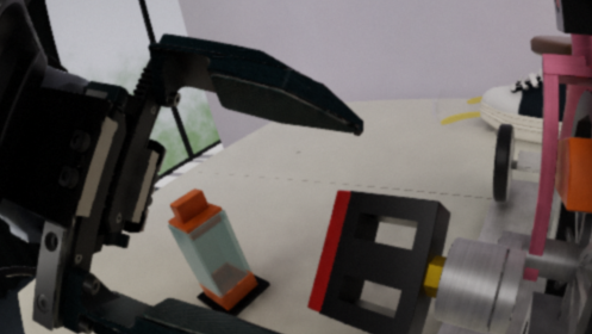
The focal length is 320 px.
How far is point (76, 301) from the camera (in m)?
0.073
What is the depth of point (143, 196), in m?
0.112
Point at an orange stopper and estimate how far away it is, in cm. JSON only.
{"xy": [187, 210], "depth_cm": 20.6}
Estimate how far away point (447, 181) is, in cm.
33.4
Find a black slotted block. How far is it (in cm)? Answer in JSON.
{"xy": [356, 249], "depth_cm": 10.6}
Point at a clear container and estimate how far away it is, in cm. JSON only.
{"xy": [209, 258], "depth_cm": 21.2}
